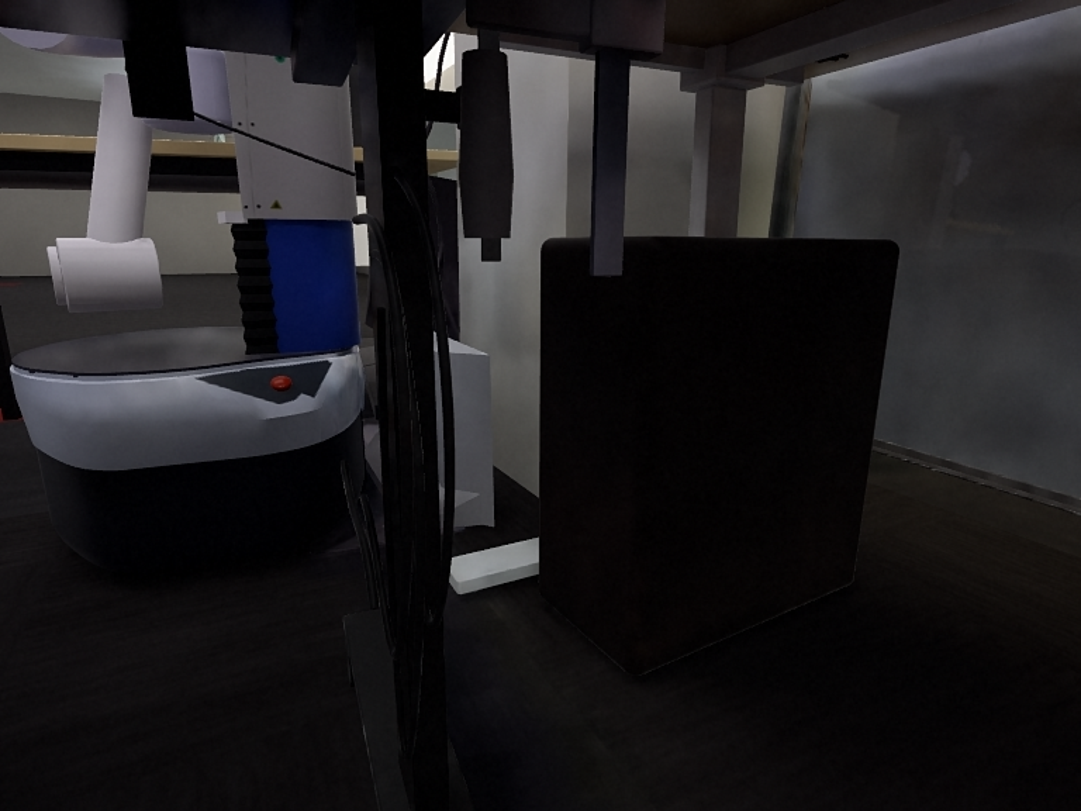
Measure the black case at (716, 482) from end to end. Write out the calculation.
Actual size: about 52.5 cm
Edges: (715, 643), (720, 236)
Size in the image = sqrt((720 - 715)^2 + (643 - 236)^2) = 407 px
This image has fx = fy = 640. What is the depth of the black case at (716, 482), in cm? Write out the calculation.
Distance = focal length * actual size / size in the image = 640 * 52.5 / 407 = 82.6 cm
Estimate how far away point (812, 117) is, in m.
1.192
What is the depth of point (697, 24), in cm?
85.7
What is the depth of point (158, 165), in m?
1.433
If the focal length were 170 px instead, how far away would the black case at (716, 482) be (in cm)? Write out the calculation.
Distance = focal length * actual size / size in the image = 170 * 52.5 / 407 = 21.9 cm
